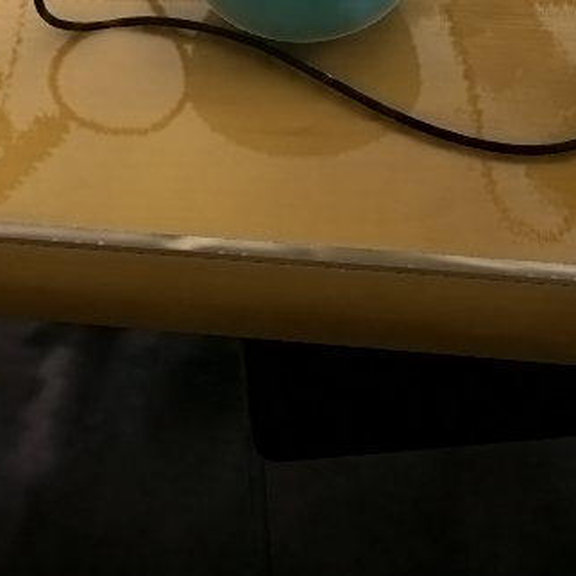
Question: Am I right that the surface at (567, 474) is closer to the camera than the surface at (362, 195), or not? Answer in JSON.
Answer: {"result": false}

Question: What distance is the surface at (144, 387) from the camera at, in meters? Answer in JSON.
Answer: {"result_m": 1.69}

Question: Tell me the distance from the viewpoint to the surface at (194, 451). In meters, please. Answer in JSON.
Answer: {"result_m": 1.62}

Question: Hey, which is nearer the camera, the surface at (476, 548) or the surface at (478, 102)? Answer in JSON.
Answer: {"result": "surface at (478, 102)"}

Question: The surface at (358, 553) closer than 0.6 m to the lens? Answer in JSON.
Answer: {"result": false}

